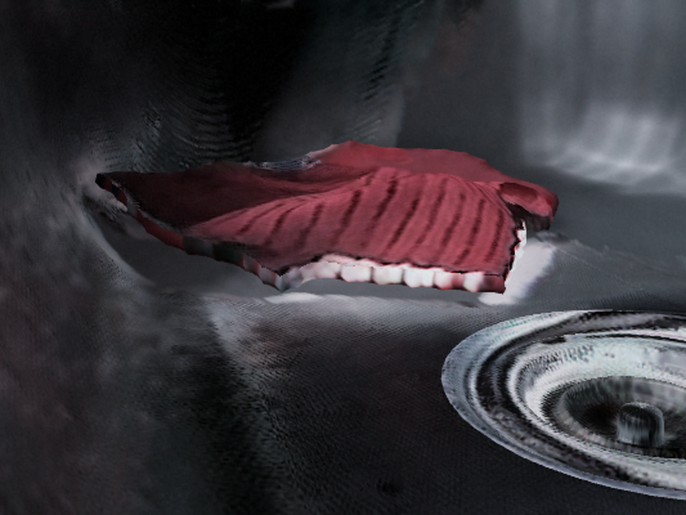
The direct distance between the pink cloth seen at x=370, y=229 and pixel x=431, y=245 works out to 0.9 inches.
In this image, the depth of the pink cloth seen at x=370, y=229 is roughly 10.2 inches.
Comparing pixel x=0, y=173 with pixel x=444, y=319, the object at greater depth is pixel x=444, y=319.
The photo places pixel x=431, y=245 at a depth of 9.9 inches.
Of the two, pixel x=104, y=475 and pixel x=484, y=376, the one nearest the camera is pixel x=104, y=475.
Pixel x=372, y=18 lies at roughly 14.0 inches from the camera.
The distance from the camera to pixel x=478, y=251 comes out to 9.9 inches.
